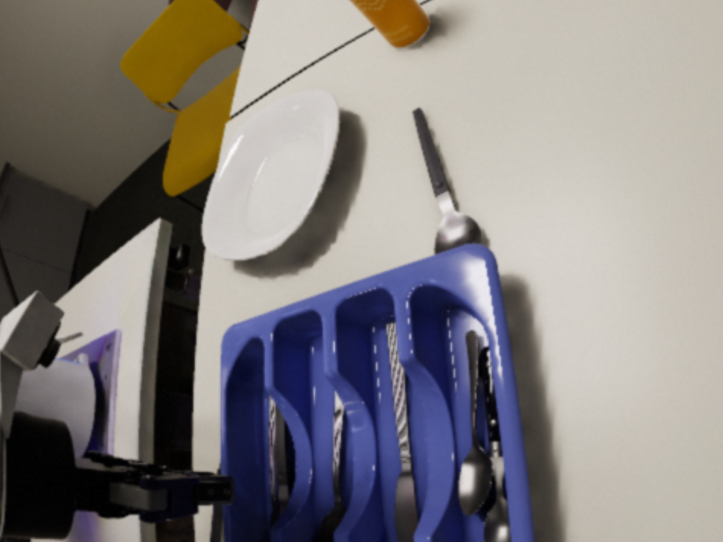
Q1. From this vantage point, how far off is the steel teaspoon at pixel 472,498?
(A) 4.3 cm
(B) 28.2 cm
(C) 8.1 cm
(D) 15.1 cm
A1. (B) 28.2 cm

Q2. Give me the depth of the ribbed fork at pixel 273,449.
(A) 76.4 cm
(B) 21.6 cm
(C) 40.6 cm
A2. (C) 40.6 cm

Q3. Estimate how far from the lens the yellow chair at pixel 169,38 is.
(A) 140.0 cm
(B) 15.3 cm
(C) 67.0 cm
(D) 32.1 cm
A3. (A) 140.0 cm

